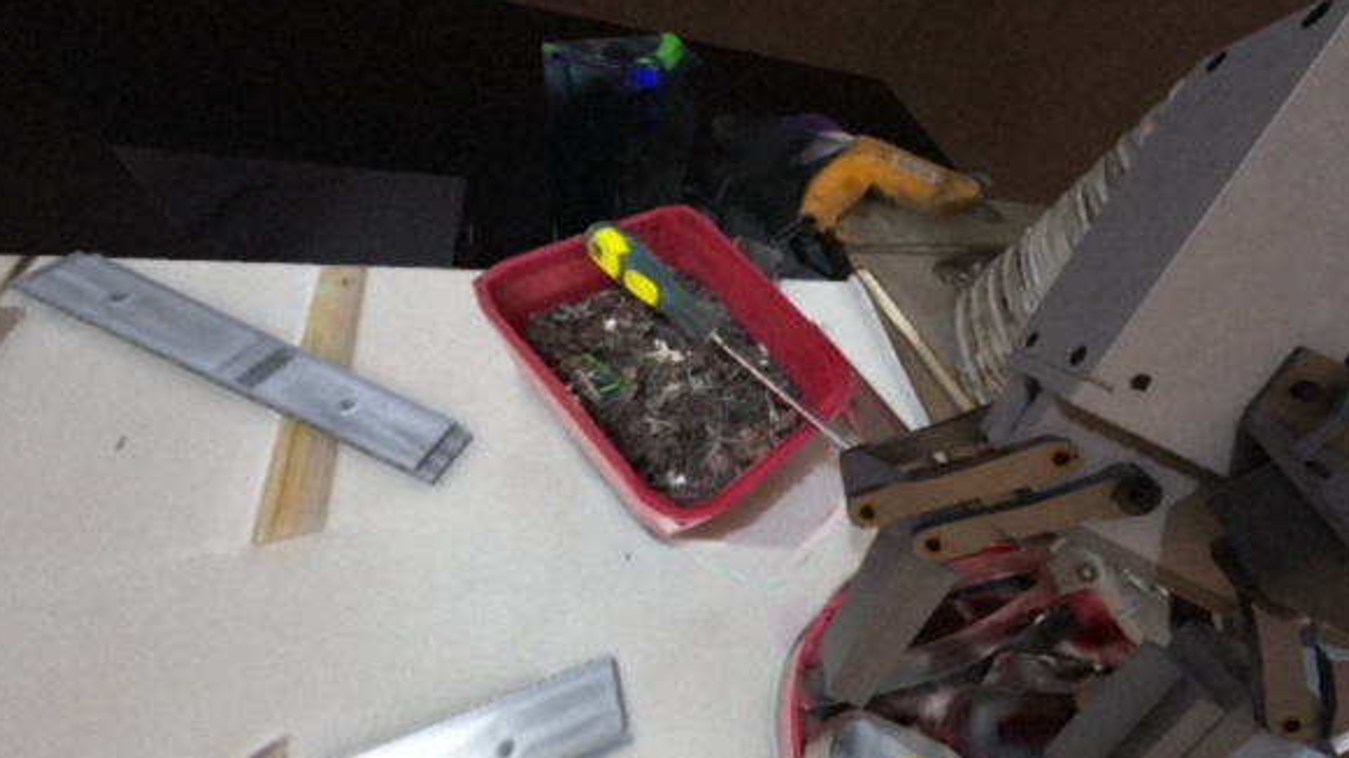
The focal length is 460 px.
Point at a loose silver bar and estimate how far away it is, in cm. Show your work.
Pixel: (401, 435)
Edges: (56, 269), (437, 447)
Apparent size = sqrt((437 - 56)^2 + (447 - 269)^2) = 421 px
Actual size: about 23.8 cm
Distance = focal length * actual size / apparent size = 460 * 23.8 / 421 = 26.0 cm
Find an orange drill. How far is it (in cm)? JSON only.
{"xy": [905, 187], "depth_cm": 51.9}
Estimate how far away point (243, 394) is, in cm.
25.0
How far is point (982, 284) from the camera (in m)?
0.431
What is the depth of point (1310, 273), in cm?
9.4
